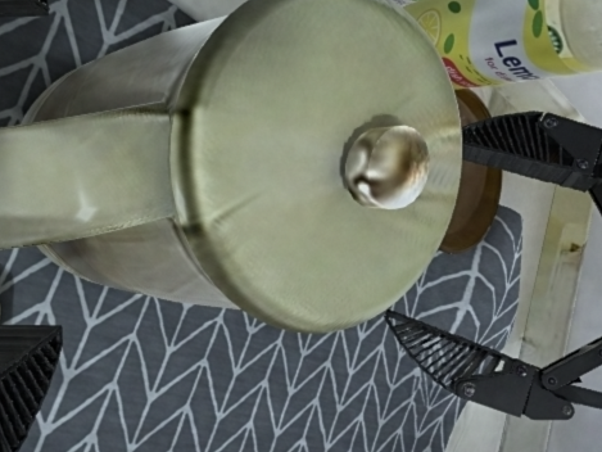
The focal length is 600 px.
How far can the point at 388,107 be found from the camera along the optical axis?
223 millimetres

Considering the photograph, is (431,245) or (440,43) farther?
(440,43)

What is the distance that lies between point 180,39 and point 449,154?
118 millimetres

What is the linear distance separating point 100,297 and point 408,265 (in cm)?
18.3

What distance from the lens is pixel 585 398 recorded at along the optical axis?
0.276m

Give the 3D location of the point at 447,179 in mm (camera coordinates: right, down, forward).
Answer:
(60, -20, 252)

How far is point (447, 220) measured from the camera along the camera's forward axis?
0.254 metres

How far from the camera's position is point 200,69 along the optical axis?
0.178 meters

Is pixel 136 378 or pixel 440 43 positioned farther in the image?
pixel 440 43

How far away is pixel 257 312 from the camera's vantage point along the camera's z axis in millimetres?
199

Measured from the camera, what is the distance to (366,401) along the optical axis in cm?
49.2

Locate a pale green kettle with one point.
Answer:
(339, 191)

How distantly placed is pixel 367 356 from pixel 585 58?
0.268m

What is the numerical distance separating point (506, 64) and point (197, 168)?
0.919 ft

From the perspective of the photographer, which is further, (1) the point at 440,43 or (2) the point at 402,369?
(2) the point at 402,369

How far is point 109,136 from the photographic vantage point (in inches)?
6.68

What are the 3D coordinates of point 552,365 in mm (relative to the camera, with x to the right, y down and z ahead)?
(122, 67, 300)

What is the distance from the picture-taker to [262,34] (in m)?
0.188
